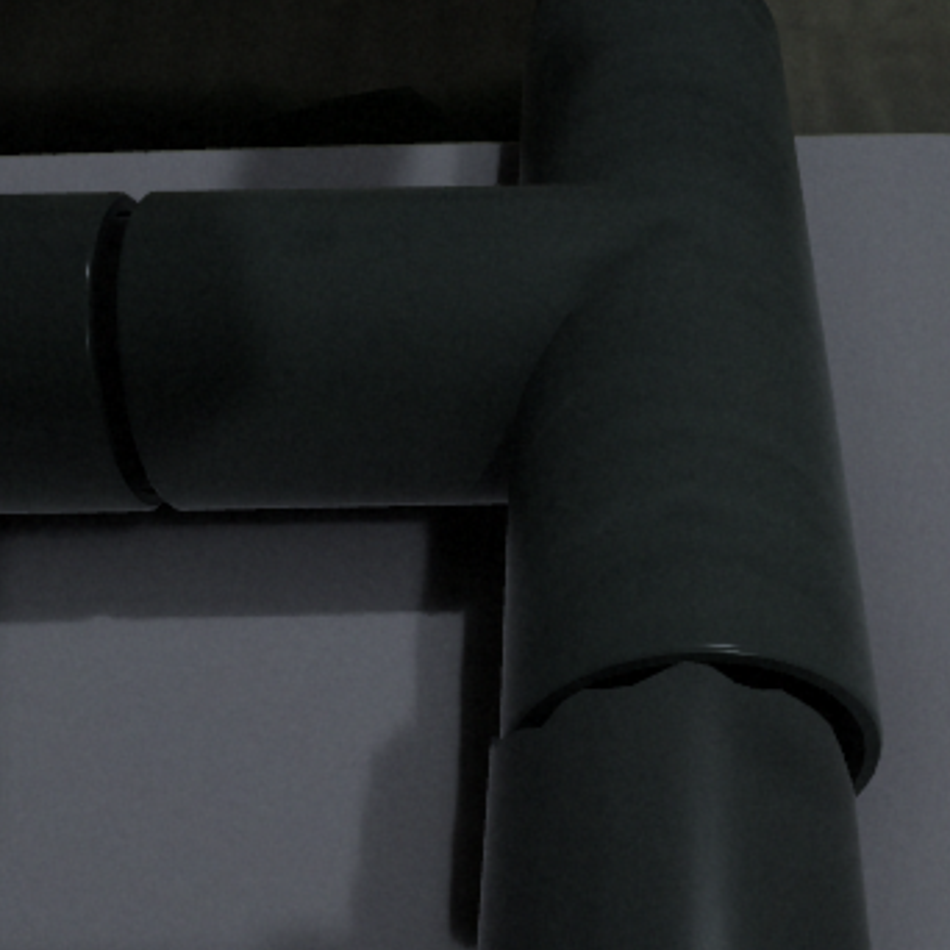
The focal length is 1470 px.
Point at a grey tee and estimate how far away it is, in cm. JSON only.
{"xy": [529, 376], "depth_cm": 13.6}
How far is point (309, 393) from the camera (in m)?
0.136
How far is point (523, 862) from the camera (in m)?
0.096
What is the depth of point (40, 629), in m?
0.150
